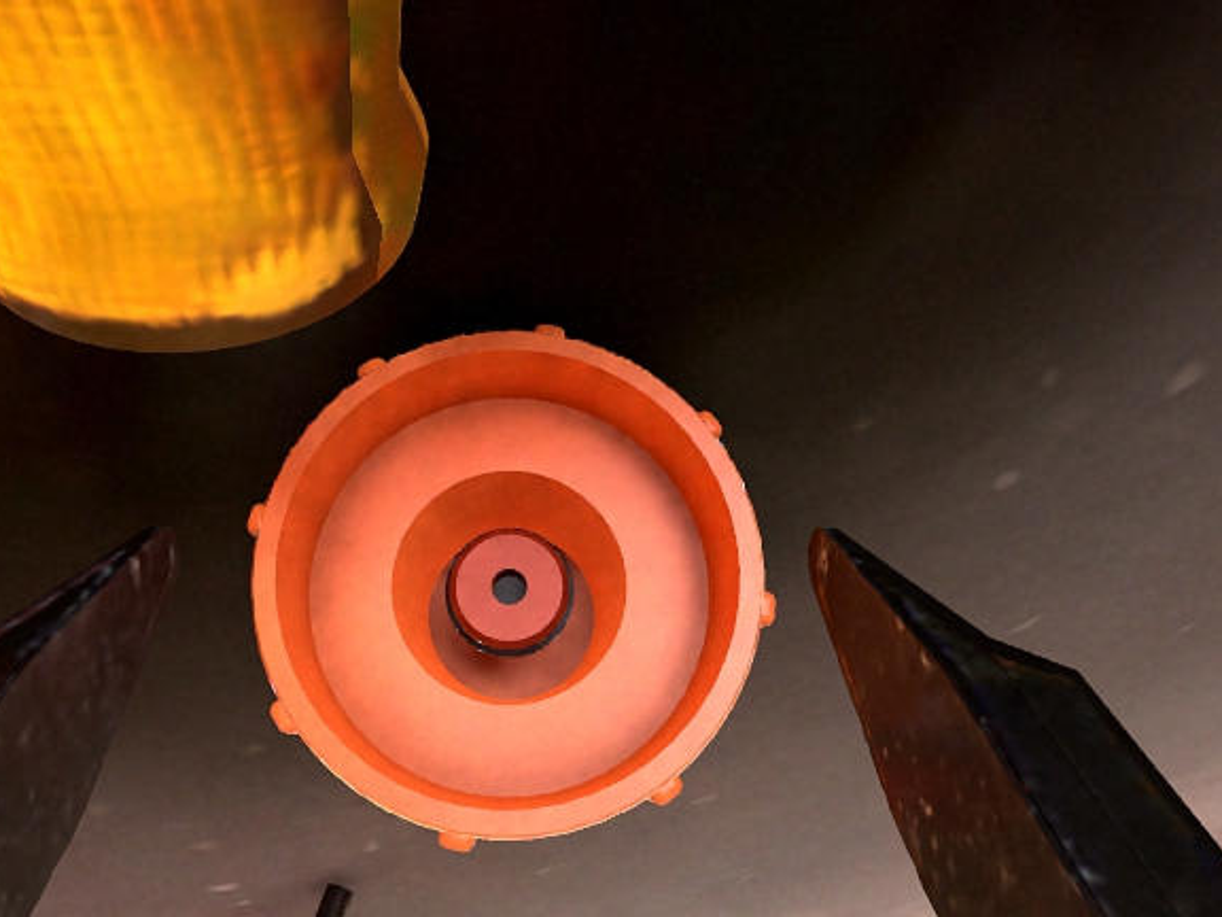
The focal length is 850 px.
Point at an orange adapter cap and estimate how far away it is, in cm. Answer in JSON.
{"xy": [548, 593], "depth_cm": 11.8}
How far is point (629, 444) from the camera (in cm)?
12.1
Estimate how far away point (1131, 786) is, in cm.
6.5
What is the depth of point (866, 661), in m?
0.093
